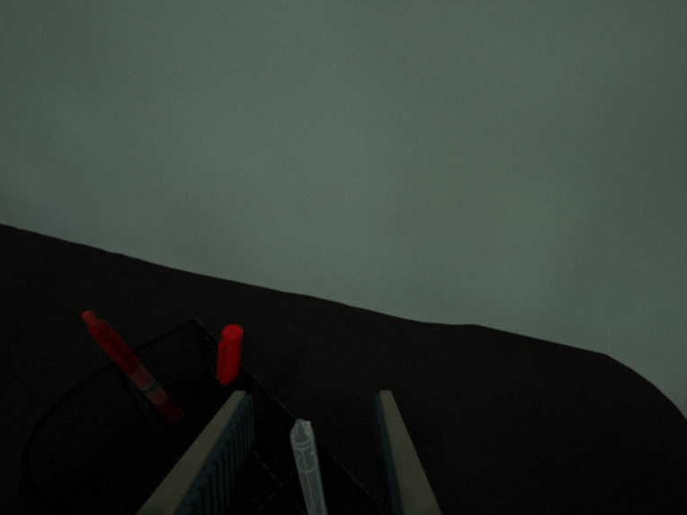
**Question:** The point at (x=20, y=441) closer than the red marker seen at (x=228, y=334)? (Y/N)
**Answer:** N.

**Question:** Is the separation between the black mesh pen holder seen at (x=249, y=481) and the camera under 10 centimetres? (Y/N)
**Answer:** N.

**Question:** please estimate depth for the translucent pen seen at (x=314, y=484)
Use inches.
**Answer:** Approx. 6.4 inches.

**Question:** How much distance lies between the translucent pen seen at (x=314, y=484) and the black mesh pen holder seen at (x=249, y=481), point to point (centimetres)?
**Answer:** Approx. 7.9 centimetres.

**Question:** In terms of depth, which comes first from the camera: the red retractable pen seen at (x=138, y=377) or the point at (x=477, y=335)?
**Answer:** The red retractable pen seen at (x=138, y=377).

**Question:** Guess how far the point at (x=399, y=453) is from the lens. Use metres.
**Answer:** Approx. 0.086 metres.

